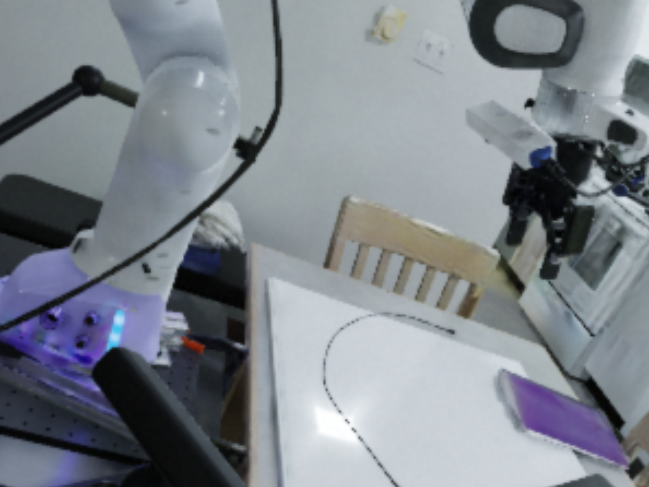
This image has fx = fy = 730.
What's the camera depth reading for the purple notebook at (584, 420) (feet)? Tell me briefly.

The purple notebook at (584, 420) sits 4.7 feet from the camera.

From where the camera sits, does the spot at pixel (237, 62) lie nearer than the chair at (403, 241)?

No.

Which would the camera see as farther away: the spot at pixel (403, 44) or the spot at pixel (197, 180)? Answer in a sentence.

Out of the spot at pixel (403, 44) and the spot at pixel (197, 180), the one further from the camera is the spot at pixel (403, 44).

